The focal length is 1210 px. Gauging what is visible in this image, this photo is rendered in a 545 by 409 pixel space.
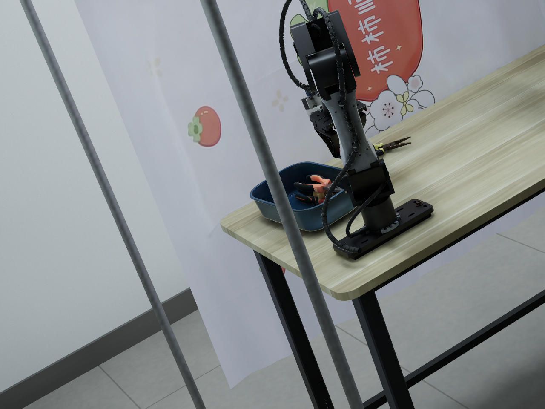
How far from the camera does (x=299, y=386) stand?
3.332m

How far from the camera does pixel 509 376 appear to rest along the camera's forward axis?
305.1 centimetres

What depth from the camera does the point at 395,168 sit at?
2556 millimetres

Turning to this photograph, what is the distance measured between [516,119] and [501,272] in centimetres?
103.3

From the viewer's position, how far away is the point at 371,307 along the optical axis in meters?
2.223

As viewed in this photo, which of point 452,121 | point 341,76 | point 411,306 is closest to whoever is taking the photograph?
point 341,76

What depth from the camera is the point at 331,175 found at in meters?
2.519

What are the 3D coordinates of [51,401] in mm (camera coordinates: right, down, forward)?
(-681, 609, 3718)

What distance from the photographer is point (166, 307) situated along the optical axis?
3891 millimetres

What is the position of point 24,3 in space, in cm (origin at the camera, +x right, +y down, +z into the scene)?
(-50.4, -40.8, 244.9)

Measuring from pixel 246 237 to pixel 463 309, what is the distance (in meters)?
1.116

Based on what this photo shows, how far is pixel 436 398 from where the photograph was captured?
307.3cm

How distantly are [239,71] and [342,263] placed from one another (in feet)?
1.931

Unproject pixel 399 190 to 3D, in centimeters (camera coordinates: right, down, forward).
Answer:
(25.8, -2.8, 244.9)

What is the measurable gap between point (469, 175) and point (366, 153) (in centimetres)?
30.0

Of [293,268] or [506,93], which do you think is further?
[506,93]

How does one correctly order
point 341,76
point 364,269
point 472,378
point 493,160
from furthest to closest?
point 472,378, point 493,160, point 364,269, point 341,76

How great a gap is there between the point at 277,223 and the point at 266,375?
103.7 centimetres

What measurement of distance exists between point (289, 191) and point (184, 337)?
1.330 metres

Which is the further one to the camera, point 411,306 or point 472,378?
point 411,306

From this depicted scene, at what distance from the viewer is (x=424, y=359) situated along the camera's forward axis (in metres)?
3.248

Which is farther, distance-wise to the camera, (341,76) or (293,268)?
(293,268)

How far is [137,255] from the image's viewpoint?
268.9 centimetres
